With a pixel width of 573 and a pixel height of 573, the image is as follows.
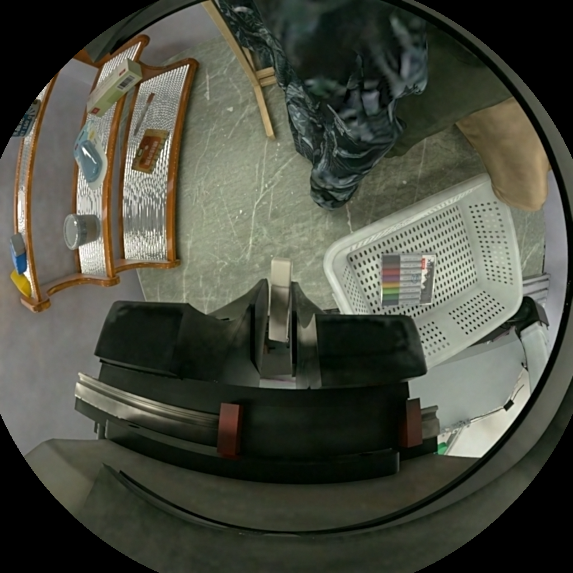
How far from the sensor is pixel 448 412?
1.545 feet

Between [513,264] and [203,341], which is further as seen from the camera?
[513,264]

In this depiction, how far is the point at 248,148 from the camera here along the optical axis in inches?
13.37

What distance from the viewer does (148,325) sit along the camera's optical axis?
0.106ft

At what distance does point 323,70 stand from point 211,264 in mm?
396

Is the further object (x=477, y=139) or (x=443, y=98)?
(x=477, y=139)

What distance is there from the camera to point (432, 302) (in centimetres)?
37.1

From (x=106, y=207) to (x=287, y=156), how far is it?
32.0cm

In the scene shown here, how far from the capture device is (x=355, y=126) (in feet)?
0.329

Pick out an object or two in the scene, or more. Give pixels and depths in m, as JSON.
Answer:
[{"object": "wooden clothes rack", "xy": [252, 73], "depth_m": 0.234}, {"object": "flat rectangular pack", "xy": [401, 282], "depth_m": 0.356}, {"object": "grey plastic basket", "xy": [437, 315], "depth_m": 0.361}]

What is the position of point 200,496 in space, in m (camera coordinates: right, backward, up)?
(-0.009, -0.013, -0.021)

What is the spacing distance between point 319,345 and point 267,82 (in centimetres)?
46.6

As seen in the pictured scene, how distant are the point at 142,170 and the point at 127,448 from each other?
50.4cm

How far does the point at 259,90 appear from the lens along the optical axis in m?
0.278

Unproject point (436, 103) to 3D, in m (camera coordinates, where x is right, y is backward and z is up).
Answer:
(0.139, -0.113, 0.169)

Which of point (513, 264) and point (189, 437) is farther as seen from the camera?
point (513, 264)

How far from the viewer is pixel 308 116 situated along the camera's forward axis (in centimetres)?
23.9

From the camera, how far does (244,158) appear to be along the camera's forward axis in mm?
347
